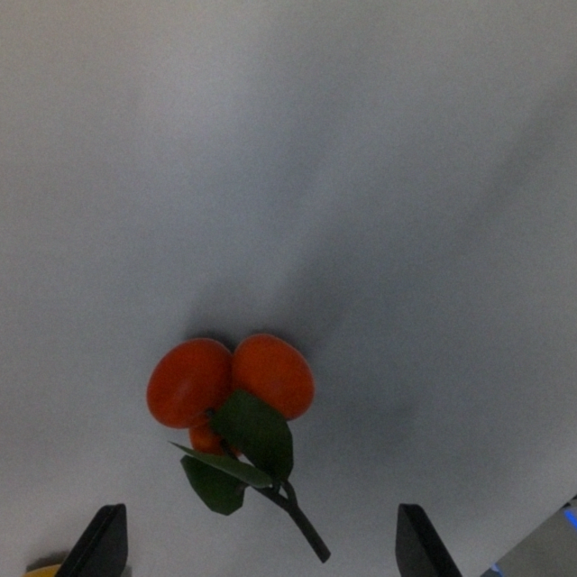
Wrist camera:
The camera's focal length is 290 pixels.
Q1. Could you work out how far sideways the hand must move to line up with point <184, 439> (inches)?
A1. left by 2.2

Q2. distance camera point <267, 364>
Give it in inches.
A2. 5.2

Q3. Horizontal and vertical move so the jaws point at point <267, 364> (inches)?
A3. right by 0.0, up by 1.4

